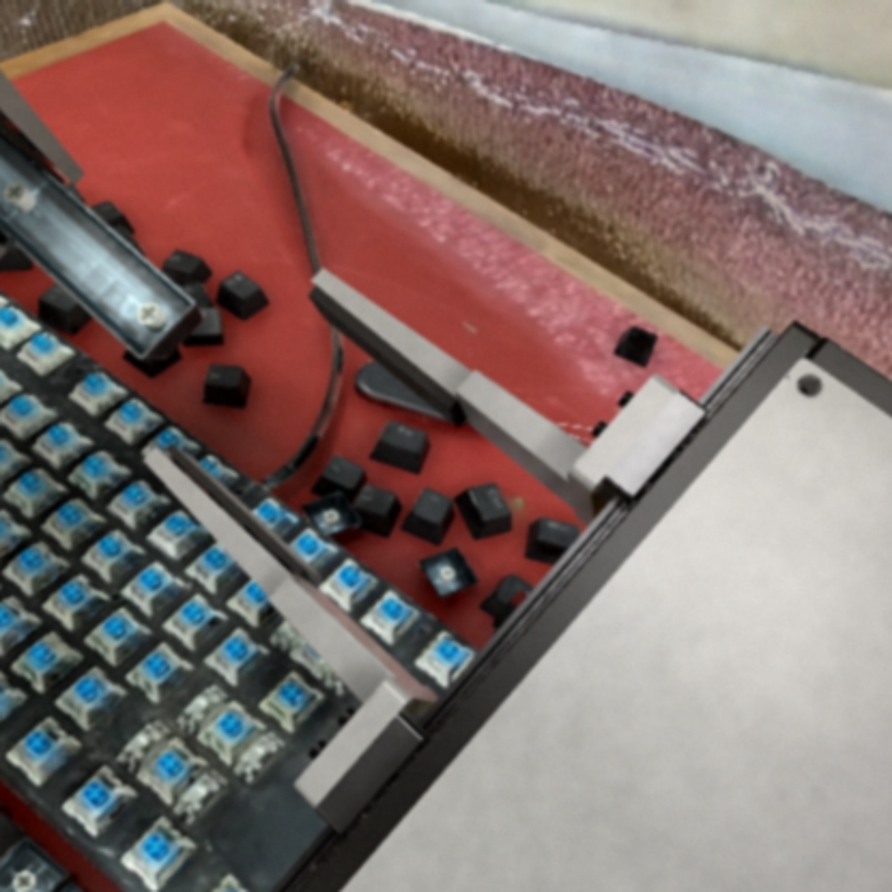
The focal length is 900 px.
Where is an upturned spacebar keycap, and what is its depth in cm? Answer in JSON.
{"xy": [11, 205], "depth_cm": 22.2}
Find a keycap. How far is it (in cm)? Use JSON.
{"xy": [239, 293], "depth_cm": 40.8}
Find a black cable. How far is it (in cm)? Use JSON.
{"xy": [282, 84], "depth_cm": 49.4}
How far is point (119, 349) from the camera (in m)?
0.388
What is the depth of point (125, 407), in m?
0.333
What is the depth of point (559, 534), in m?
0.368
